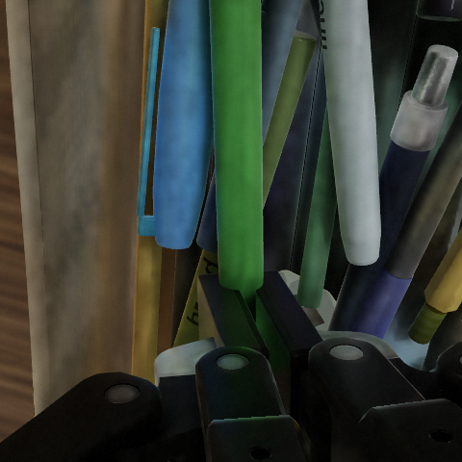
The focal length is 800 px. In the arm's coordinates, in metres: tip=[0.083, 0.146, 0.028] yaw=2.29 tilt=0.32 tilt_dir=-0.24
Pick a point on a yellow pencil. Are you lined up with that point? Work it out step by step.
Yellow pencil: at (448, 279)
Going straight down, the gripper lands at: (243, 250)
Error right in the image ≈ 0.046 m
Error up in the image ≈ 0.001 m
Image right, in the arm's axes = (cos(yaw), sin(yaw)) = (cos(2.29), sin(2.29)) = (-0.659, 0.752)
Image up, in the arm's axes = (-sin(yaw), cos(yaw)) = (-0.752, -0.659)
Move = error right × image right + error up × image up = 0.046 × (-0.659, 0.752) + 0.001 × (-0.752, -0.659) = (-0.031, 0.034) m
Target = tip + move = (0.083, 0.146) + (-0.031, 0.034) = (0.052, 0.180) m
Length of the move = √((-0.031)² + 0.034²) = 0.046 m
Lined up (within 0.02 m)? 0.046 ≥ 0.02, so no
